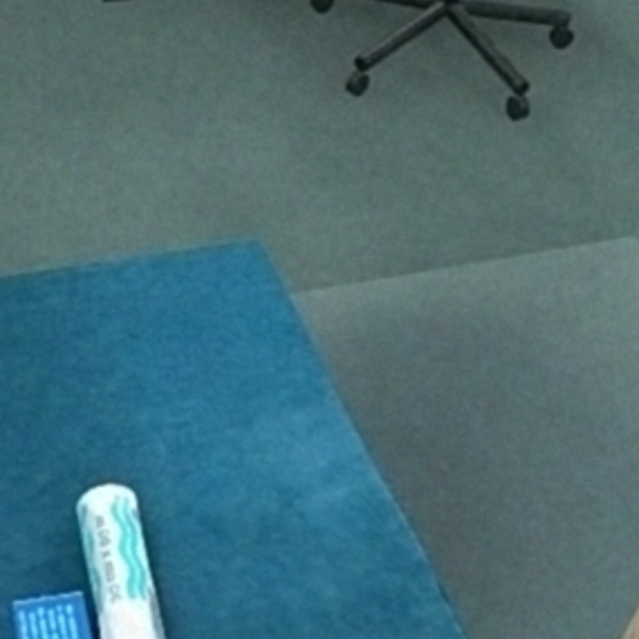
<question>Is pixel (146, 606) more than 60 centimeters from where the picture was taken? Return a boolean.</question>
<answer>true</answer>
<question>Is pixel (124, 581) more than 40 centimeters from where the picture was taken? Return a boolean.</question>
<answer>true</answer>
<question>Is pixel (117, 561) more than 60 centimeters from where the picture was taken? Return a boolean.</question>
<answer>true</answer>
<question>Is pixel (104, 561) more than 200 centimeters from where the picture was taken? Return a boolean.</question>
<answer>false</answer>
<question>Is pixel (137, 626) more than 200 centimeters from where the picture was taken? Return a boolean.</question>
<answer>false</answer>
<question>How far apart, point to point, are pixel (137, 626) and pixel (124, 581) (centimeters)? Leave out the unit.</question>
<answer>4.1</answer>
